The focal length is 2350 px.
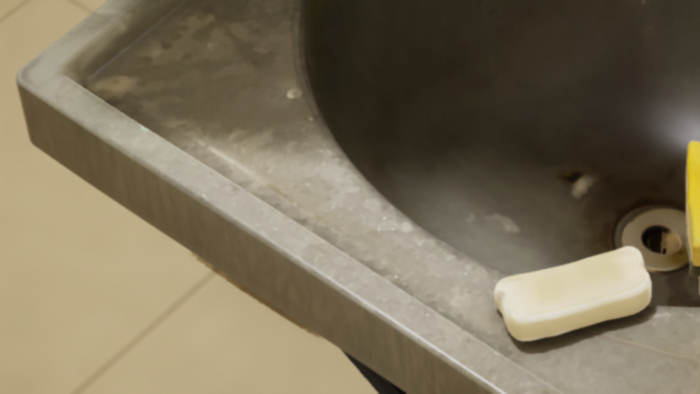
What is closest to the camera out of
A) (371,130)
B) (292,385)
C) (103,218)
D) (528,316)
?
(528,316)

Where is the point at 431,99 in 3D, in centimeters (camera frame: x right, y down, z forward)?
(5.7, -6.8, 165.0)

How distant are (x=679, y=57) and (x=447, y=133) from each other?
0.183 metres

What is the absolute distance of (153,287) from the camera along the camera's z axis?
239.6 centimetres

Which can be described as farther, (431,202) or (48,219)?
(48,219)

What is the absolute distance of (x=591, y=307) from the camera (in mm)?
1302

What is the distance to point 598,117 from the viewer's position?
66.43 inches

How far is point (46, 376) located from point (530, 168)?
819mm

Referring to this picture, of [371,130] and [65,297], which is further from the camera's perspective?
[65,297]

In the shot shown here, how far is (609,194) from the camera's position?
165.4 centimetres

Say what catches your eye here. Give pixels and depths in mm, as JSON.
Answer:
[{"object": "cream soap bar", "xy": [595, 290], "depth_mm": 1308}]

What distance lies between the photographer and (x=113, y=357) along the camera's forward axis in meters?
2.339

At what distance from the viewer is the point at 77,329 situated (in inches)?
93.13

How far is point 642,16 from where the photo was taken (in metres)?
1.698

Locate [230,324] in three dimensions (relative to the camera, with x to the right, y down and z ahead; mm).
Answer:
(-120, 128, 2358)

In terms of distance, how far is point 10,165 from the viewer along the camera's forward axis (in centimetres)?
252.2

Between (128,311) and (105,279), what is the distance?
0.168ft

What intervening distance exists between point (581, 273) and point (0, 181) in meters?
1.293
